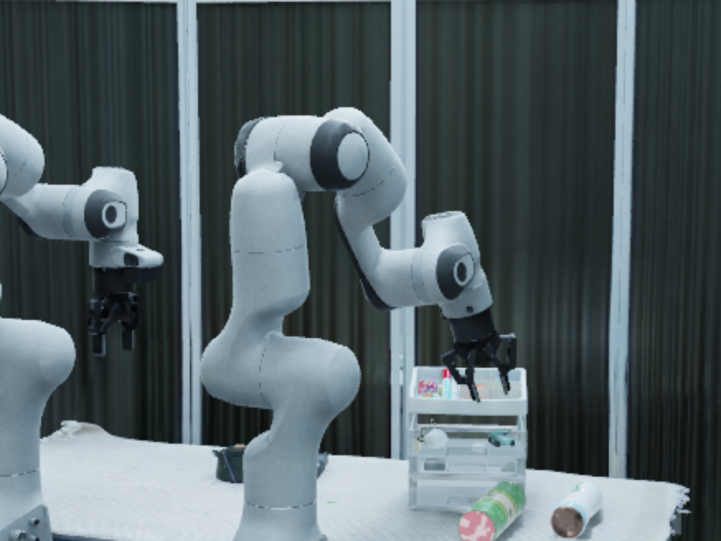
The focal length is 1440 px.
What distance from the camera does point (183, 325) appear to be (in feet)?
11.475

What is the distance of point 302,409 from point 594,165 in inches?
60.05

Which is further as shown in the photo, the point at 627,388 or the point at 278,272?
the point at 627,388

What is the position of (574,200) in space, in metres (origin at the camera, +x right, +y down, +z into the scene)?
(0.503, -0.164, 3.398)

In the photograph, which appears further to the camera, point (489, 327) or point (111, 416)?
point (111, 416)

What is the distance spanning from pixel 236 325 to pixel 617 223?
152.1cm

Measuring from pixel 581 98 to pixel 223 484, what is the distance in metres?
1.260

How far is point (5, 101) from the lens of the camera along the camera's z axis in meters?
3.338

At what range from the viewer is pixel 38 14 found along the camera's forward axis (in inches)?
131.51

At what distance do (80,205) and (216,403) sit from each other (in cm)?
113.7

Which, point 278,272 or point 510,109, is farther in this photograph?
point 510,109

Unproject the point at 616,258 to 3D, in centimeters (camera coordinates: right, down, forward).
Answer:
(60.0, -2.9, 339.3)

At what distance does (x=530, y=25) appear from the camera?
3366mm

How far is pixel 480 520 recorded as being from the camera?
2.397m

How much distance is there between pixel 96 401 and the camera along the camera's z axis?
3.465 meters

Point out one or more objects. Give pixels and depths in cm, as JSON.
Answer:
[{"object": "white drink bottle", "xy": [565, 518], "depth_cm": 245.9}, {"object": "green chip can", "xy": [499, 505], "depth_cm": 245.4}]

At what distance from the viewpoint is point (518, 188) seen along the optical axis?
3408 millimetres

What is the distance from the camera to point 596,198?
3.393 meters
